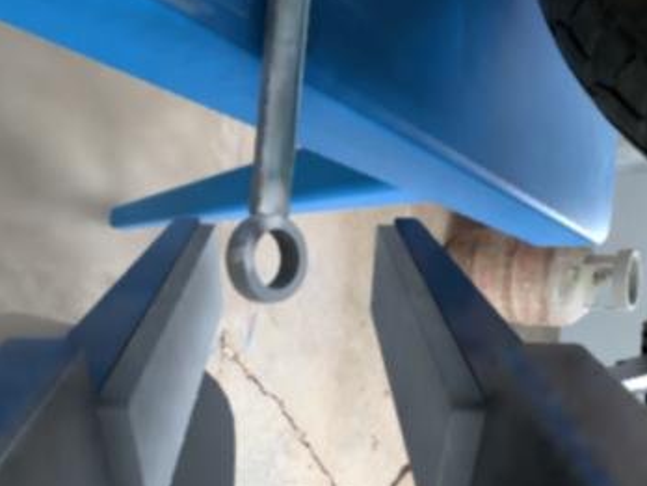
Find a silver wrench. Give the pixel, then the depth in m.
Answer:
[287,62], 0.129 m

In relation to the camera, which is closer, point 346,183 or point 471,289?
point 471,289

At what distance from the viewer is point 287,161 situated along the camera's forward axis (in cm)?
12.9

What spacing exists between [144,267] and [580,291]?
1623 millimetres

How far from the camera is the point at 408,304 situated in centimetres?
6.0

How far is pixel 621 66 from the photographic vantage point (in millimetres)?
193

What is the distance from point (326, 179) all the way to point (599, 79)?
29.2cm

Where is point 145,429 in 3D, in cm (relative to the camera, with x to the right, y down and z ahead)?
(-1.7, 1.8, 4.4)

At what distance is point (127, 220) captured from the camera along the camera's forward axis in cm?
80.1

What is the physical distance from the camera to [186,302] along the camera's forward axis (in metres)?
0.06

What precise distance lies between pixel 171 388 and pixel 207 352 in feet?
0.07

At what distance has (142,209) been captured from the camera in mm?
763

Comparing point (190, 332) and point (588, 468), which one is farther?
point (190, 332)

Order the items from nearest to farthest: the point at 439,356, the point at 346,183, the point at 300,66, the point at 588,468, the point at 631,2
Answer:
the point at 588,468, the point at 439,356, the point at 300,66, the point at 631,2, the point at 346,183

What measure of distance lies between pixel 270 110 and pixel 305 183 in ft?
1.22

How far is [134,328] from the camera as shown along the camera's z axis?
0.166ft

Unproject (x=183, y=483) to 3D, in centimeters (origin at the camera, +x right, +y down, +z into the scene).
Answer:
(-15.4, 26.3, 50.4)

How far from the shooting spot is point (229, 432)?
0.55 metres
